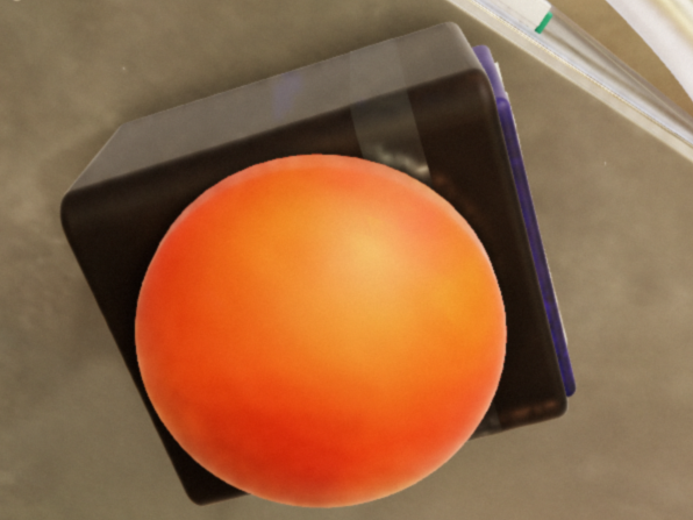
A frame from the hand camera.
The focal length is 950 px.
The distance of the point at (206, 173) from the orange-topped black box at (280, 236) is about 0.035 meters.
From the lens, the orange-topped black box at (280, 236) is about 0.194 meters away.
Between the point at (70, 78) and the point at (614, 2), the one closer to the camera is the point at (70, 78).
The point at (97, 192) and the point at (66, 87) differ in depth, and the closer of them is the point at (97, 192).
